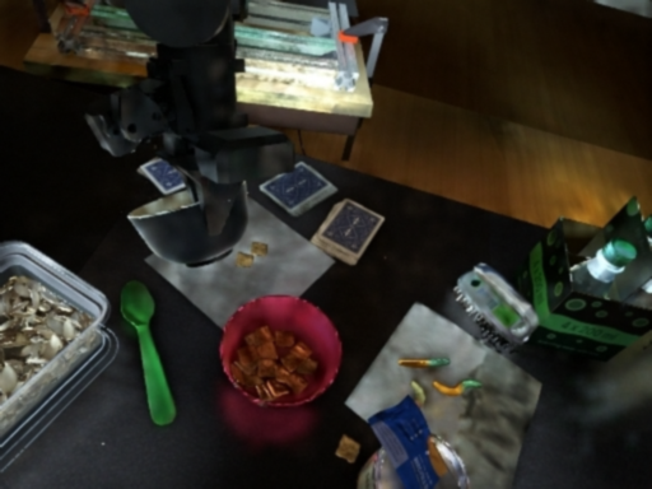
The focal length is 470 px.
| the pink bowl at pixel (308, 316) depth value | 20.4 inches. |
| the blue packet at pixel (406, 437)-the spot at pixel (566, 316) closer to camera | The blue packet at pixel (406, 437). |
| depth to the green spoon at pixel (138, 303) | 20.3 inches. |
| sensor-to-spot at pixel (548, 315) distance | 21.0 inches. |
